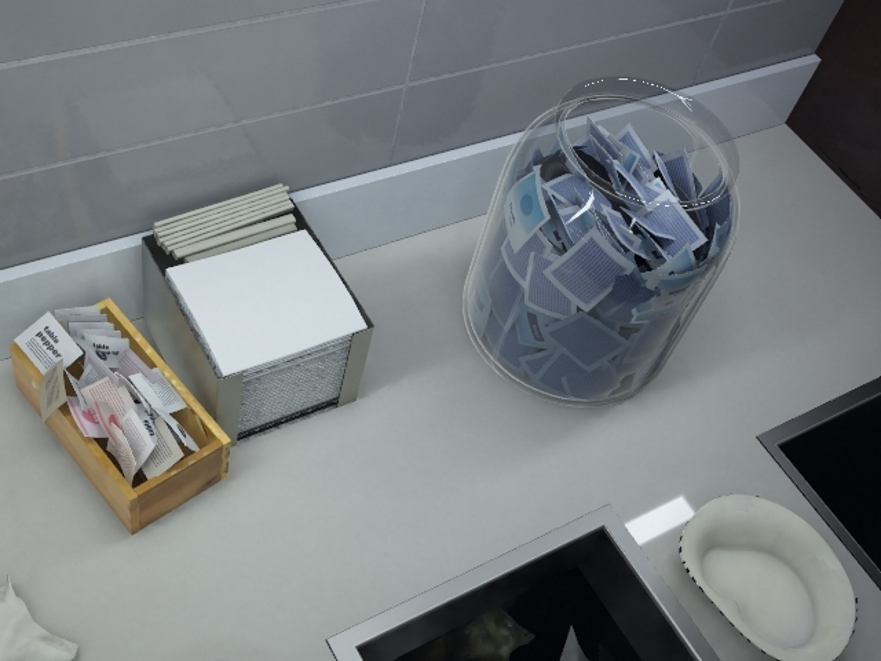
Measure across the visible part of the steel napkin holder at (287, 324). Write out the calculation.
Real size ≈ 20.8 cm
Edges: (187, 212), (313, 413)
Apparent size = √((313 - 187)² + (413 - 212)²) = 237 px
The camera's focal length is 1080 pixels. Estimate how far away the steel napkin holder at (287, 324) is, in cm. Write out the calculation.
Depth = focal length × real size / apparent size = 1080 × 20.8 / 237 = 94.8 cm
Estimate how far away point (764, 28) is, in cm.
121.9
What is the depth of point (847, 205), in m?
1.32
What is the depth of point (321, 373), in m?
0.94
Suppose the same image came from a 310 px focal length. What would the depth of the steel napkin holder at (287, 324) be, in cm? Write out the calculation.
Depth = focal length × real size / apparent size = 310 × 20.8 / 237 = 27.2 cm
